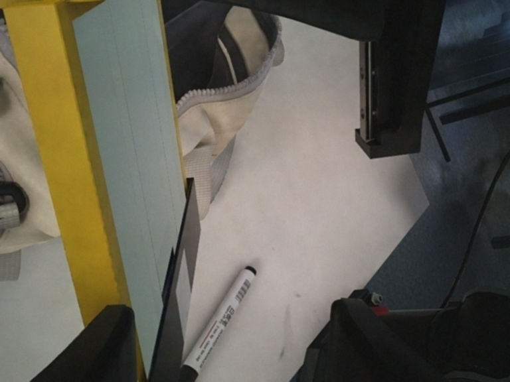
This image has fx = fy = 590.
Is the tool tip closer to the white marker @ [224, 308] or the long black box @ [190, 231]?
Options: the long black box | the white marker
the long black box
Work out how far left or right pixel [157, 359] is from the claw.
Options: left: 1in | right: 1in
left: 1in
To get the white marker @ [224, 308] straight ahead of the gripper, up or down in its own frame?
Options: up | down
down
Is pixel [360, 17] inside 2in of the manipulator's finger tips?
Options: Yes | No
No
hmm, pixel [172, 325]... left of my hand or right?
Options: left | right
left
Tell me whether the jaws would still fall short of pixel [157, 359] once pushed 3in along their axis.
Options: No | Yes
No
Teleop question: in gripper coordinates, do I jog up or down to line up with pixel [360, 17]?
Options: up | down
up
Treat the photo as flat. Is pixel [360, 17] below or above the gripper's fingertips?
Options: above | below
above
